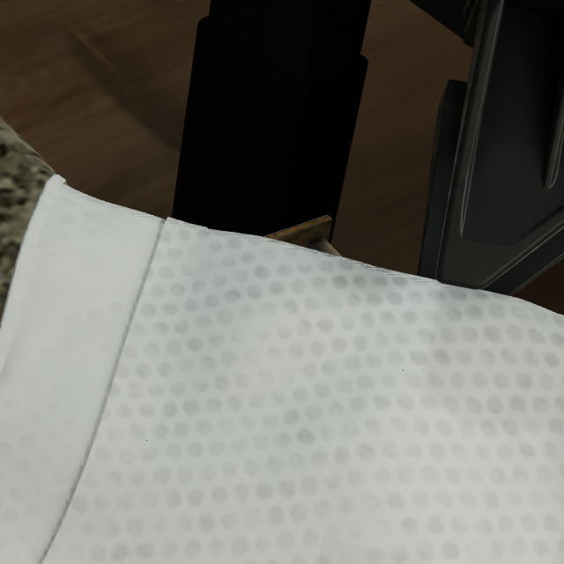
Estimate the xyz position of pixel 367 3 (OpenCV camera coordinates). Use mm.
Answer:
(48, -157, 1177)

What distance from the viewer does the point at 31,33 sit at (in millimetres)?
2149

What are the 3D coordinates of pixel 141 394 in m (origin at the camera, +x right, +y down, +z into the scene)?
(-0.035, 0.028, 0.525)

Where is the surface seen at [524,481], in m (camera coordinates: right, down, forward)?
(0.062, 0.051, 0.529)

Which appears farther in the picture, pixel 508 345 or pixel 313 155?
pixel 313 155

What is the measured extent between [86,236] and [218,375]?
0.05m

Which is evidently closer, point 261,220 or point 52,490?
point 52,490

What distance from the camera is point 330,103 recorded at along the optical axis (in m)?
1.20

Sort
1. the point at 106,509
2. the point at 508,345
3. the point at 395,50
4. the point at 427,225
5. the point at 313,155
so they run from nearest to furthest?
the point at 106,509 → the point at 508,345 → the point at 427,225 → the point at 313,155 → the point at 395,50

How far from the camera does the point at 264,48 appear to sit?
1187 mm

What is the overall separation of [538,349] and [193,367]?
92 millimetres

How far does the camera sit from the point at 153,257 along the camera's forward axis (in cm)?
54.4

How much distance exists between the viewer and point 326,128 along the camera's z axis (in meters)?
1.22

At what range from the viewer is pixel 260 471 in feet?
1.69

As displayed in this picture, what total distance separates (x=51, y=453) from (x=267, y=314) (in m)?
0.07

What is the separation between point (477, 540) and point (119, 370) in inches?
3.91

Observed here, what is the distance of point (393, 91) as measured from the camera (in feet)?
7.09

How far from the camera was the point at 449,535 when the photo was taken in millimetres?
516

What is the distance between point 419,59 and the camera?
7.240 ft

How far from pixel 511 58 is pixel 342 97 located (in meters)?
0.68

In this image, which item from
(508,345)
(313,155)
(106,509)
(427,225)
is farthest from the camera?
(313,155)

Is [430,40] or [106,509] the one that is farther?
[430,40]

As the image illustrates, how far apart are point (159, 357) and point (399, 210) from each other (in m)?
1.51
